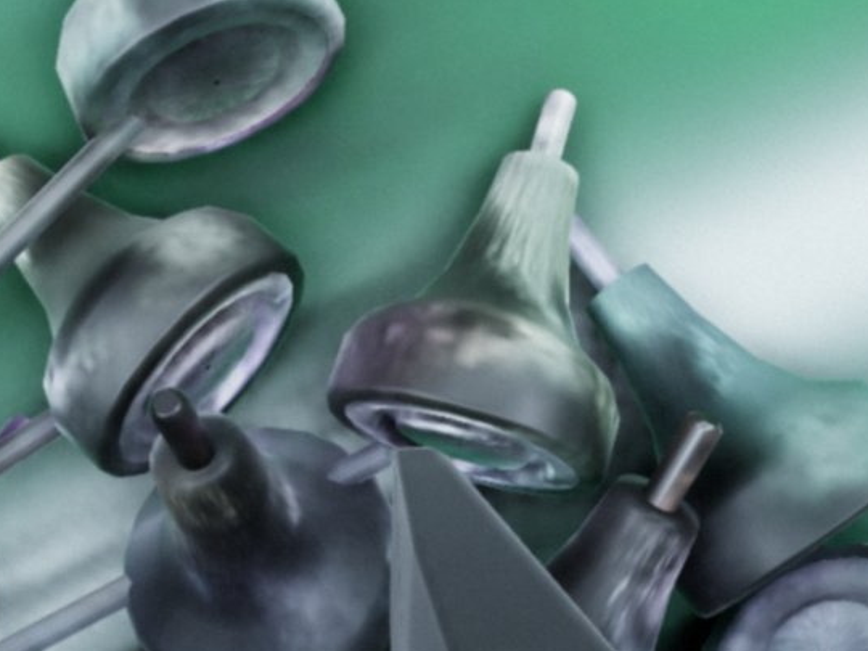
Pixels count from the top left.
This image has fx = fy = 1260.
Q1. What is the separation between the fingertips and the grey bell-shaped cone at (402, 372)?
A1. About 29 millimetres.

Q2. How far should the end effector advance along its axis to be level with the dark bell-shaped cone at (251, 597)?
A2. About 14 millimetres.

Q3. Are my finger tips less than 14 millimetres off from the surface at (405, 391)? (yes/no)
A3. No.

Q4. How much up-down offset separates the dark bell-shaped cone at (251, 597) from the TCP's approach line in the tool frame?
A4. Down by 21 millimetres.

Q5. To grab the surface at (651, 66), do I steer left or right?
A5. Right.

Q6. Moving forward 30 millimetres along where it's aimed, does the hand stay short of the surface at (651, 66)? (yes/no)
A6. Yes.

